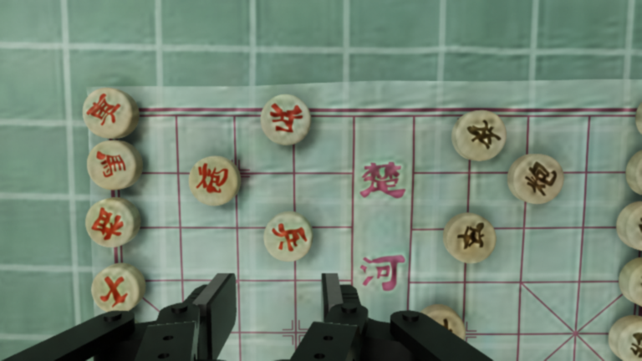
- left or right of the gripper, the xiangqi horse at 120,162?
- Left.
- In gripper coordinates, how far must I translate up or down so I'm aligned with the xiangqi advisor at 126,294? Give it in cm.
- 1.4 centimeters down.
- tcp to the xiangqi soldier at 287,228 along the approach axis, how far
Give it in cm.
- 4.3 centimeters.
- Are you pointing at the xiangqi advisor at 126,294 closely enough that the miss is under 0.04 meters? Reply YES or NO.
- NO.
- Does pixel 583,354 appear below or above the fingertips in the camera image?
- Below.
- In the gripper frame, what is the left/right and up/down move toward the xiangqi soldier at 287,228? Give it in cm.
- 0.1 centimeters right, 2.1 centimeters up.
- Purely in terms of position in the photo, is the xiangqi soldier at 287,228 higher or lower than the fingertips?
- Higher.
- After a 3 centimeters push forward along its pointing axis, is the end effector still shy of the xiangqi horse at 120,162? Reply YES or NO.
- YES.
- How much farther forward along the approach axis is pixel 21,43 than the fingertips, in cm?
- 5.7 centimeters.
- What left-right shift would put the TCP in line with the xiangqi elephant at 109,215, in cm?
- 8.9 centimeters left.
